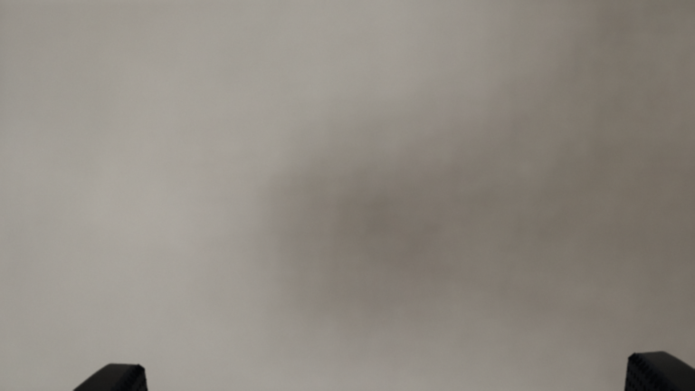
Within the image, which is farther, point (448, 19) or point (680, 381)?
point (448, 19)

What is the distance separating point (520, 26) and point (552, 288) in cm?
7.1

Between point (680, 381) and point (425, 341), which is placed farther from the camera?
point (425, 341)

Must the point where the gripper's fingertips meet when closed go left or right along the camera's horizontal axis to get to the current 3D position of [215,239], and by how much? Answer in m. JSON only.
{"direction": "left", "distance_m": 0.042}

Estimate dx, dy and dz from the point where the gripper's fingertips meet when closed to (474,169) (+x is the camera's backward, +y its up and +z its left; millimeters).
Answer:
(-88, 38, -28)

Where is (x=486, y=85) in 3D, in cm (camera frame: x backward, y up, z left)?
(-20.6, 2.9, -3.6)

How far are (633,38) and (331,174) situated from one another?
86mm

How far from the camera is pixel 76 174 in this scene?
0.212 meters

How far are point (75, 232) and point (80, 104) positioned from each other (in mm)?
35

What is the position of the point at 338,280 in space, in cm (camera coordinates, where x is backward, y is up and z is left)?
(-21.5, -2.3, 0.2)

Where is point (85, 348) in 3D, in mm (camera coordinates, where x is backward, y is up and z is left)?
(-220, -43, 73)

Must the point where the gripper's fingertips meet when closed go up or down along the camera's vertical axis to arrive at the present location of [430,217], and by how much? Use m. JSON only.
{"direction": "up", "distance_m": 0.025}

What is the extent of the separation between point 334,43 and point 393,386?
9.5cm

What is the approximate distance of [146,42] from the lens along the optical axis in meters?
0.206

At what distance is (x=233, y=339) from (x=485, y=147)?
3.42 inches

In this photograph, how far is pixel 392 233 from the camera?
21.3cm

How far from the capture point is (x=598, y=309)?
0.706 ft

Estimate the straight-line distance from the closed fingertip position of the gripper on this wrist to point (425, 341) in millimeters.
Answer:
97

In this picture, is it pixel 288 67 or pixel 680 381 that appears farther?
pixel 288 67

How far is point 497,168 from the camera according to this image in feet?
0.687

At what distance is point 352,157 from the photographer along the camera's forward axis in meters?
0.210

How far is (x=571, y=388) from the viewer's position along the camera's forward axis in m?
0.219

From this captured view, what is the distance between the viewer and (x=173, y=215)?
8.39 inches

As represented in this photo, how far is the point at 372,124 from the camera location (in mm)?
208

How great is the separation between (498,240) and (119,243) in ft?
0.338
